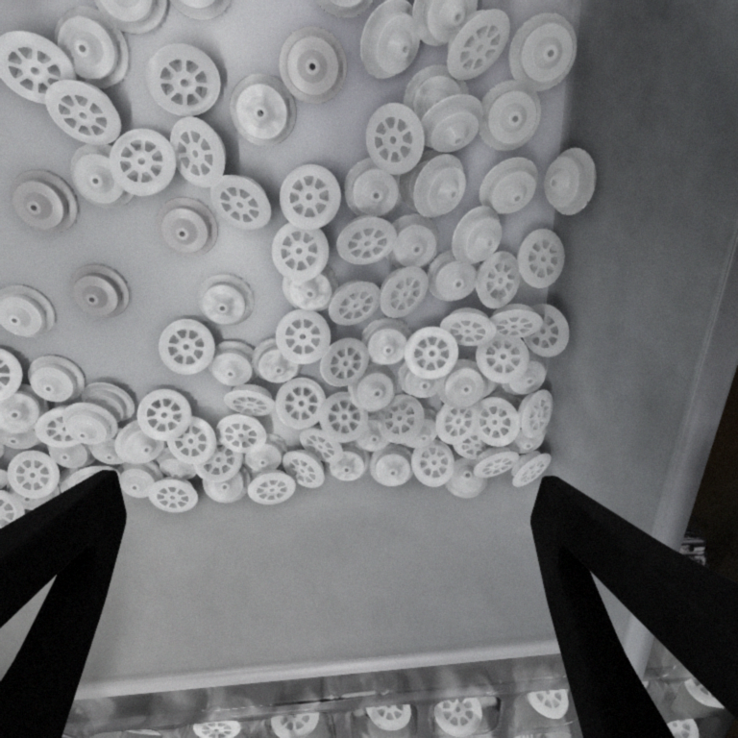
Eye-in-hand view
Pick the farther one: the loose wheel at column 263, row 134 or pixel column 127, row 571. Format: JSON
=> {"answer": "pixel column 127, row 571"}
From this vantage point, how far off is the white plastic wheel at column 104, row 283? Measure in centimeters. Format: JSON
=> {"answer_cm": 25.9}
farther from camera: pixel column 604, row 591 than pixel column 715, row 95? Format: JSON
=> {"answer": true}
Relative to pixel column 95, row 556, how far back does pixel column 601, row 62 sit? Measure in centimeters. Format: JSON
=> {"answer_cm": 11.3}
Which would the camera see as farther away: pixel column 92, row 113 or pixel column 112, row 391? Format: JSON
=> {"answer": "pixel column 112, row 391"}
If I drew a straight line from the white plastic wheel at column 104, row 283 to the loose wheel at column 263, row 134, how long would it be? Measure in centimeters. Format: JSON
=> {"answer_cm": 10.5}
